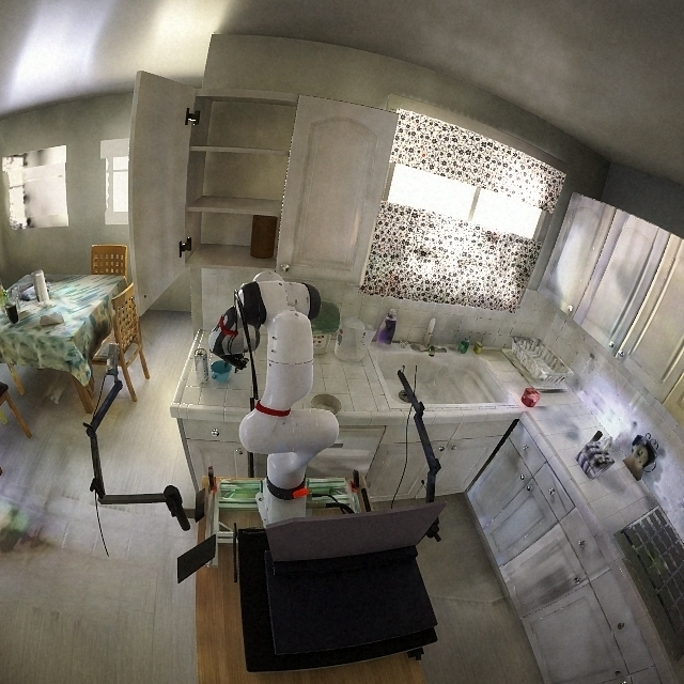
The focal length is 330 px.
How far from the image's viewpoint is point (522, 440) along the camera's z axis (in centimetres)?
162.0

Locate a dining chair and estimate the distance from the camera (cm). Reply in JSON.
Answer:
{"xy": [103, 352], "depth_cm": 205.4}

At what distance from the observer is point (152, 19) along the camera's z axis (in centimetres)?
67.6

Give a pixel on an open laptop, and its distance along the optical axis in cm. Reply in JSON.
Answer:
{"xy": [360, 561], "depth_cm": 66.0}

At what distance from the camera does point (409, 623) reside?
0.547 metres

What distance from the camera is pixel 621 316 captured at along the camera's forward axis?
1294mm

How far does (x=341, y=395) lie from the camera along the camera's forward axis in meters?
1.509

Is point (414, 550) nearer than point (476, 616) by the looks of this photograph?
Yes

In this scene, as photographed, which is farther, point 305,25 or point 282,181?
point 282,181

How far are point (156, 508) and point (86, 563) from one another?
60.3 centimetres

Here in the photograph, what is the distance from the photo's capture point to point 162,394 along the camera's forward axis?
2.452 m

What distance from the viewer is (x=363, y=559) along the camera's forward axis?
666 millimetres

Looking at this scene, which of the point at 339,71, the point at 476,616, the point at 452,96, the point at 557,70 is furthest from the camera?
the point at 476,616

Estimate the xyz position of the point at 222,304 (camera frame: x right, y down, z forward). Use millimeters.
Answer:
(-632, -201, 1684)

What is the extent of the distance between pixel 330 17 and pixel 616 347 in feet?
6.372

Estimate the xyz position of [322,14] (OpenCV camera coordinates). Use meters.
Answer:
(-0.067, -1.114, 0.742)

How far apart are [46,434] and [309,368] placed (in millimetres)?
2489

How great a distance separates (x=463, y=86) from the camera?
3.968 ft

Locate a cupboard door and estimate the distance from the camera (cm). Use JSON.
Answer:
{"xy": [561, 271], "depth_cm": 172.2}

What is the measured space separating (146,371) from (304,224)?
2.115 metres

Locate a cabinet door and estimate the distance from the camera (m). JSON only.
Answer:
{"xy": [529, 585], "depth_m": 1.286}
